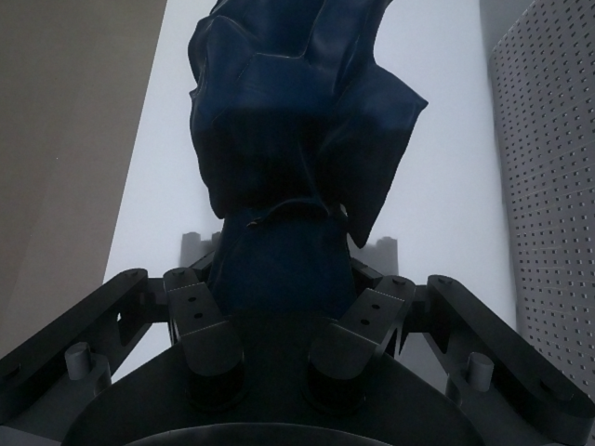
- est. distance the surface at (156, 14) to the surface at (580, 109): 1.514 m
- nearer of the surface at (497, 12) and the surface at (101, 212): The surface at (497, 12)
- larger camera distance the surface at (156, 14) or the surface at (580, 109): The surface at (156, 14)
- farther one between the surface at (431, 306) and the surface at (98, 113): The surface at (98, 113)
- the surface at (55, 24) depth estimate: 1.030 m
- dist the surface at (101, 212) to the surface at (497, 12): 1.166 m
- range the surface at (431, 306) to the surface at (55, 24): 1.771 m
